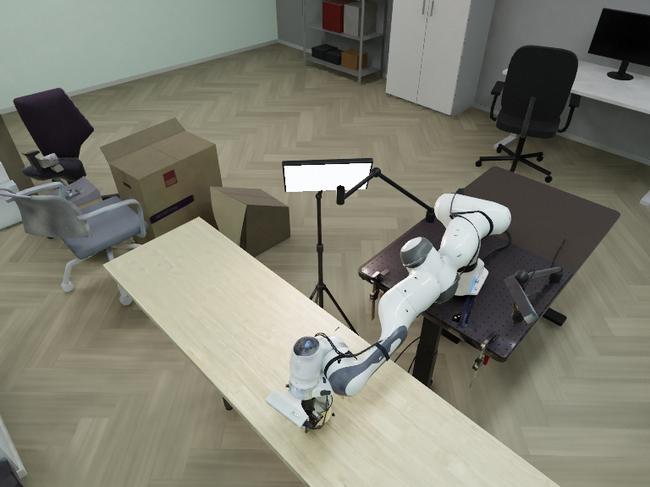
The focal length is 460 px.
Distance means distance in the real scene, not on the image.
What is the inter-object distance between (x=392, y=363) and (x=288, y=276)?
1.466 meters

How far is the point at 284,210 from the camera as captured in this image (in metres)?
3.177

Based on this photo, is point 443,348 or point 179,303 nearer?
point 179,303

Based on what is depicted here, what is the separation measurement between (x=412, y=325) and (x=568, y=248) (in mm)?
979

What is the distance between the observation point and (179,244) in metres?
2.198

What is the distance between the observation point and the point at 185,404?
7.587 feet

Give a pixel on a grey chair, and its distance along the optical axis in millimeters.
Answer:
(111,216), 2829 millimeters

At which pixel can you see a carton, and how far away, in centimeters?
[238, 222], 292.0 centimeters

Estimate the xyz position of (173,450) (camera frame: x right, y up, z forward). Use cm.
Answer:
(-69.4, -95.1, 213.1)

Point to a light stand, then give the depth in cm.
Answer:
(320,288), 235.8 cm

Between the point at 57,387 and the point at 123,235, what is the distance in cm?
87.4

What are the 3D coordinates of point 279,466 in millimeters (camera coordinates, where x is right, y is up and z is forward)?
(-202, -997, 2074)

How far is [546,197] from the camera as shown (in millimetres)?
2376

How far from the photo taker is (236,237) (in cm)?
297.1

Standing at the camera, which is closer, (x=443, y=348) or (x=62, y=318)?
(x=443, y=348)

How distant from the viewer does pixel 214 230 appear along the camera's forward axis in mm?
2284

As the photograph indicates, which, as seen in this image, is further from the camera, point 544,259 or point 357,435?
point 544,259

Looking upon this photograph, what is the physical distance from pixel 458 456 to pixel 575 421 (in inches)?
46.52

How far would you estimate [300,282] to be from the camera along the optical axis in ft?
9.818

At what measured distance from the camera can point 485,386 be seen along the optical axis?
7.850ft
